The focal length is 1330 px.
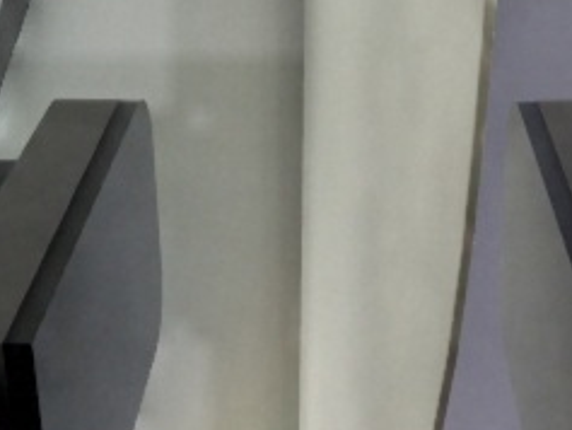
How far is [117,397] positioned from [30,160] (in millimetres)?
18

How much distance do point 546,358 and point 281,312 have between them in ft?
0.454

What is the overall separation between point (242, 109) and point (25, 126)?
0.034 metres

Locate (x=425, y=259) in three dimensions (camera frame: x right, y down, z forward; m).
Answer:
(0.015, 0.005, 0.144)

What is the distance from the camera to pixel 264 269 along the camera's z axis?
0.221 metres

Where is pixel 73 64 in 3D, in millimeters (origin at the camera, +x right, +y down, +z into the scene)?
(-33, -23, 205)

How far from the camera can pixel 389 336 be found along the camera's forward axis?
0.521 feet

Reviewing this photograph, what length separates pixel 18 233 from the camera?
0.083m

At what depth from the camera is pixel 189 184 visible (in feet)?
0.702

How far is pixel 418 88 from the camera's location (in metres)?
0.143

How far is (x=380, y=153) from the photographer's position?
0.528 feet

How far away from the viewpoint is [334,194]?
187 millimetres

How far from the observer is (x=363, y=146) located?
169 mm

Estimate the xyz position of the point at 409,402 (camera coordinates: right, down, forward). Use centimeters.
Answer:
(1.4, 2.1, 15.1)

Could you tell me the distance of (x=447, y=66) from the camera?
13.3 centimetres
